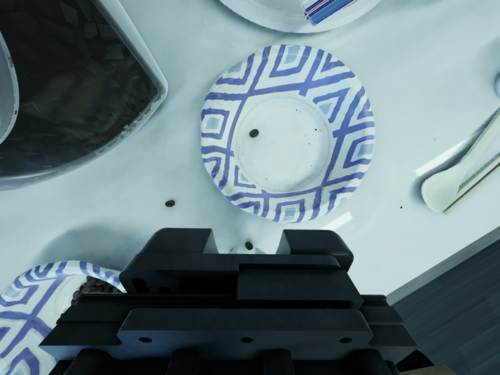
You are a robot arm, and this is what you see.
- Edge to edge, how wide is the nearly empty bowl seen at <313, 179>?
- My estimate is 14.7 cm.
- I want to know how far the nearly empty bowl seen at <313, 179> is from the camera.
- It's roughly 15.8 cm from the lens.
